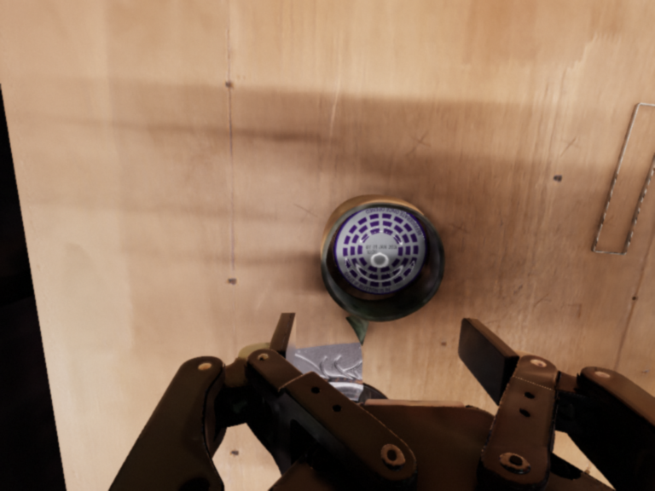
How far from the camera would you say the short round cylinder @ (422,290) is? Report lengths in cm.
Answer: It's 21.2 centimeters away.
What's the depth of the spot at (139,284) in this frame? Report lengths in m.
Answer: Roughly 0.227 meters from the viewpoint.
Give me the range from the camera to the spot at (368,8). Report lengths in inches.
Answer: That's 7.4 inches.
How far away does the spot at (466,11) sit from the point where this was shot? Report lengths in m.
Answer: It's roughly 0.189 meters from the lens.
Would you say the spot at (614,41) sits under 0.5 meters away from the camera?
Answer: Yep
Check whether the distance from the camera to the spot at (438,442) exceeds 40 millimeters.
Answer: Yep
